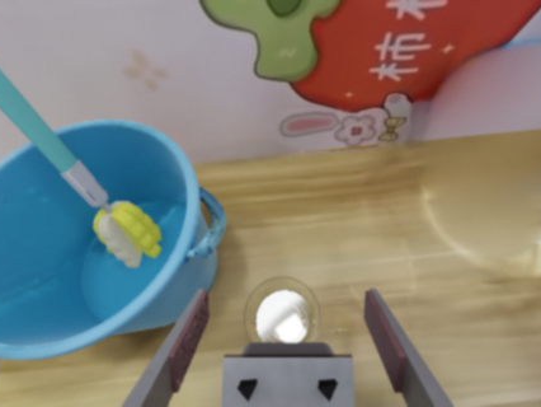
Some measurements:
Q: does the tool need to go right to center on the sponge brush near (x=132, y=228)
(yes/no)
A: no
Q: Left or right: which way must the jaws travel to line up with the point at (x=42, y=159)?
A: left
Q: What tool-frame translation puts the tip on the clear glass tumbler near (x=295, y=313)? Answer in mm.
A: right: 9 mm, down: 97 mm, forward: 136 mm
Q: I'm trying to aim at the point at (x=36, y=188) — tell me the sideways and up/down shift. Answer in mm.
A: left: 250 mm, up: 48 mm
Q: How far to go forward till I'm level with the sponge brush near (x=132, y=228)? Answer in mm.
A: ~149 mm
Q: to point at the point at (x=90, y=314) how must the gripper move in left right and up down
Answer in mm.
A: left: 217 mm, down: 93 mm
